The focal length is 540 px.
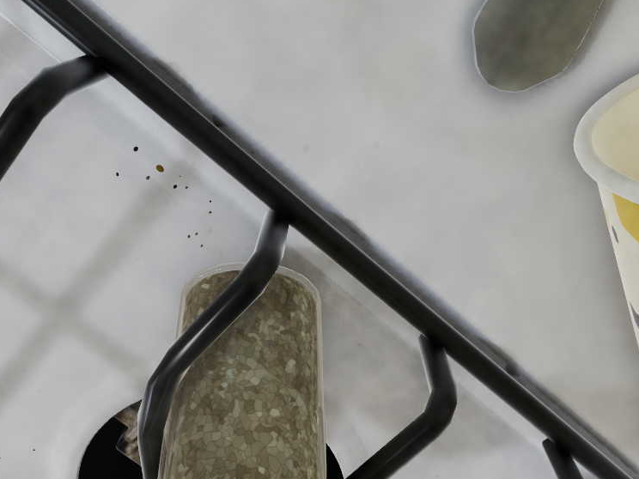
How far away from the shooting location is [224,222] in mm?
166

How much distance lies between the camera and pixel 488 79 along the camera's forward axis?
129mm

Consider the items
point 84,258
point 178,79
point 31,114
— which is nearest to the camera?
point 31,114

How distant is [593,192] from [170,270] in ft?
0.40

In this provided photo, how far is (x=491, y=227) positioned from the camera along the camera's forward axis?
146 mm

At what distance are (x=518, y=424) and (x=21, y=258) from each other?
17.6 cm

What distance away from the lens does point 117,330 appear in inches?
6.87

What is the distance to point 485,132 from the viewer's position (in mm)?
138

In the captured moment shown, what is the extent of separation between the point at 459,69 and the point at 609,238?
0.06 m

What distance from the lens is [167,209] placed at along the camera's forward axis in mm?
163

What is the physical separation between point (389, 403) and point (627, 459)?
0.07m

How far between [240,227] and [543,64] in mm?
91

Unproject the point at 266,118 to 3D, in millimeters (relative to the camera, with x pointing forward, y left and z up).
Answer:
(133, 13, 30)

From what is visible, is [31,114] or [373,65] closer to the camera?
[31,114]

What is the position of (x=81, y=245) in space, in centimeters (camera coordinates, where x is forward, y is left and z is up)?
(16.5, 7.6, -0.2)

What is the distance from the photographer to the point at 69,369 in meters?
0.18

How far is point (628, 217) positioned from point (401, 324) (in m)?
0.08

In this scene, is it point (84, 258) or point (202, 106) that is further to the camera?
point (84, 258)

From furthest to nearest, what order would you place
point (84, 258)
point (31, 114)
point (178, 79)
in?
point (84, 258)
point (178, 79)
point (31, 114)

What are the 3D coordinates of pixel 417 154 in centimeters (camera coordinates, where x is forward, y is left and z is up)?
(13.9, -2.4, 2.1)

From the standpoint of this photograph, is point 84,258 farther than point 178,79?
Yes

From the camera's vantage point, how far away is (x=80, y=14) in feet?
0.40

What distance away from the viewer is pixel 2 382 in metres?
0.18
